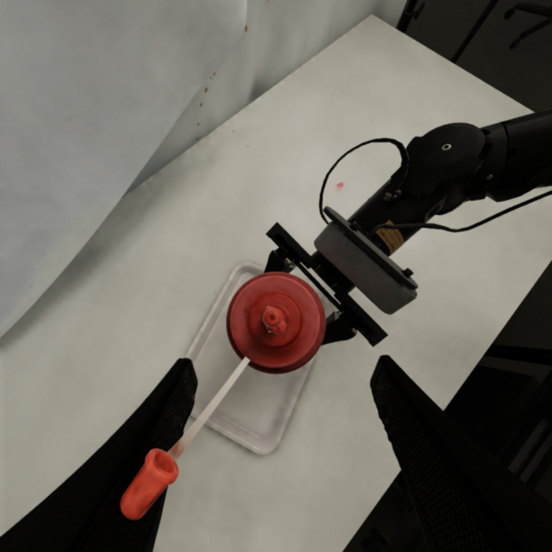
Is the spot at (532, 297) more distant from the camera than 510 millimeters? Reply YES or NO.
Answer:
YES
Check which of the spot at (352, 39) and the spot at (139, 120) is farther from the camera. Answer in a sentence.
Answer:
The more distant is the spot at (352, 39).
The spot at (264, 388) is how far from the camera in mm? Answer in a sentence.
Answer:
The depth is 325 millimeters.
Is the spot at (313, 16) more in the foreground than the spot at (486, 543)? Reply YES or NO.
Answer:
NO
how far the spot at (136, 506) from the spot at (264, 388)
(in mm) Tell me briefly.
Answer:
Estimated: 305 millimeters.
